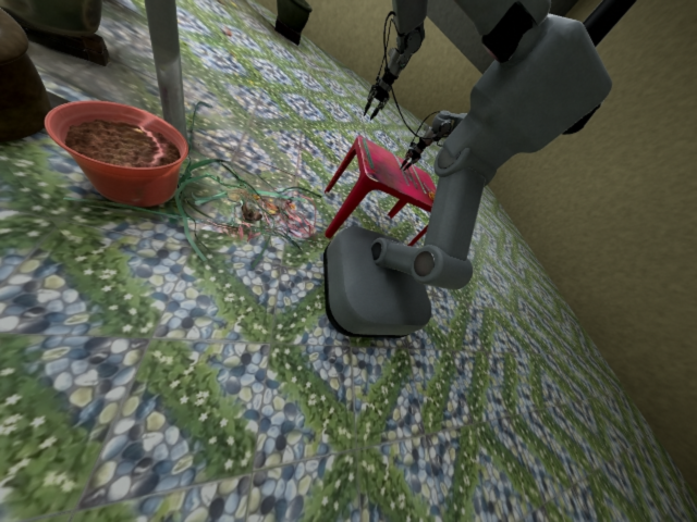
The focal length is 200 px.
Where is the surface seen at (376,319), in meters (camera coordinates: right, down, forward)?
(0.124, 0.259, 0.898)

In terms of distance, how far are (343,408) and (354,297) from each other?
49.2 centimetres

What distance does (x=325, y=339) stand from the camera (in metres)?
1.004

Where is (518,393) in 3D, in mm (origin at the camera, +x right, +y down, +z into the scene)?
(1286, 998, 1522)

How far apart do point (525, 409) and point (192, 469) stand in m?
2.007

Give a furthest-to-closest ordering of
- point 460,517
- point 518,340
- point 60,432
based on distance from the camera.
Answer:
point 518,340 > point 460,517 > point 60,432

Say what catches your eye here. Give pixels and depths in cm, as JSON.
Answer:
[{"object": "green strip scraps", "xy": [188, 168], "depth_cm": 109.4}]

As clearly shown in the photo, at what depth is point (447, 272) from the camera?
72.1cm

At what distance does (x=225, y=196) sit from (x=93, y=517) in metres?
1.172

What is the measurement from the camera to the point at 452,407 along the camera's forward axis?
46.05 inches

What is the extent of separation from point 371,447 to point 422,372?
48.4cm

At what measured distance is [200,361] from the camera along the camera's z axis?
739 mm

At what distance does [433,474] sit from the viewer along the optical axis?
93.5cm

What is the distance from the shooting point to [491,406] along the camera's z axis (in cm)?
132.2

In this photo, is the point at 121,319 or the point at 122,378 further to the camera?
the point at 121,319

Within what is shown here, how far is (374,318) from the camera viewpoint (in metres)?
0.894

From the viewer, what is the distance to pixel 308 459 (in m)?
0.748

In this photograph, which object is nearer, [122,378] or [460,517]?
[122,378]
